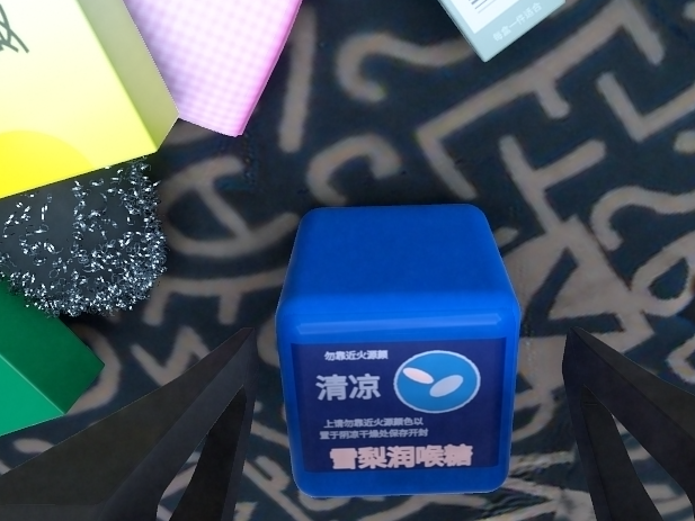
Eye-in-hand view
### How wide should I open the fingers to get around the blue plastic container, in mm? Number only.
51

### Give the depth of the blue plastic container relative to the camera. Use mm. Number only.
128

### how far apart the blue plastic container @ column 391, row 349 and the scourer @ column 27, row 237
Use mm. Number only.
93

